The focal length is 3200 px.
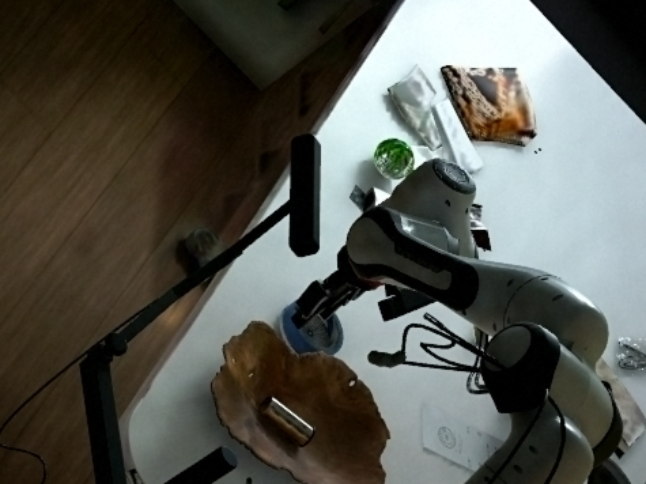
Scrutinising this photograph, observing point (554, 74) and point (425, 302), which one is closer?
point (425, 302)

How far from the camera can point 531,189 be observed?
16.953 ft

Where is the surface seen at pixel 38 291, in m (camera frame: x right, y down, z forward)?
(-0.478, 0.083, 5.381)

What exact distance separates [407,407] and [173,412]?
473mm

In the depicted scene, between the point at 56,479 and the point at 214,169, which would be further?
the point at 214,169

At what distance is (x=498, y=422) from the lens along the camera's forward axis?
4823 millimetres

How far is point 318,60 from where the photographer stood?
244.55 inches

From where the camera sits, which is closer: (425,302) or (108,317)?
(425,302)

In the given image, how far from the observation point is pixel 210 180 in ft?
19.096

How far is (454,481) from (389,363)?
0.781 m

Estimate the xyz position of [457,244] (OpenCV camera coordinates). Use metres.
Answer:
(0.178, 0.003, 4.244)

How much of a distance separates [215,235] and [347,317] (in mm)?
1028

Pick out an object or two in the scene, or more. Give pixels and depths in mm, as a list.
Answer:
- white packet [463,151]: 5080 mm
- wooden tray [344,467]: 4492 mm
- metal cylinder [308,433]: 4456 mm
- white paper [461,442]: 4738 mm
- patterned packet [497,118]: 5156 mm
- green ball [395,157]: 4884 mm

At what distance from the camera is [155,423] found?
4320 millimetres

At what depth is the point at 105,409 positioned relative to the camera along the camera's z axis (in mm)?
3800

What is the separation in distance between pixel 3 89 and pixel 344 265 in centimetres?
134.5

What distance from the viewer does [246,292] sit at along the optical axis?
15.007ft

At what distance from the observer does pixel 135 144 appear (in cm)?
572.7
